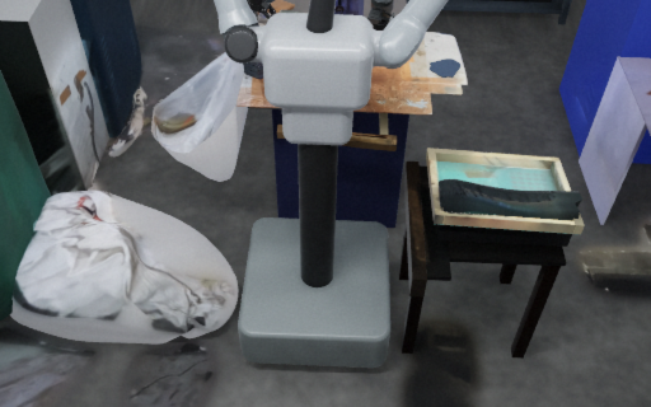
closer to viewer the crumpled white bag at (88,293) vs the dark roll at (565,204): dark roll
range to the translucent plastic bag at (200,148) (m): 2.62
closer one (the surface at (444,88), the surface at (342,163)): surface at (444,88)
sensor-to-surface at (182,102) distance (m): 2.97
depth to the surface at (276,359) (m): 2.68
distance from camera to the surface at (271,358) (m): 2.67
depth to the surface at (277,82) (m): 1.96
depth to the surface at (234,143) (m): 2.60
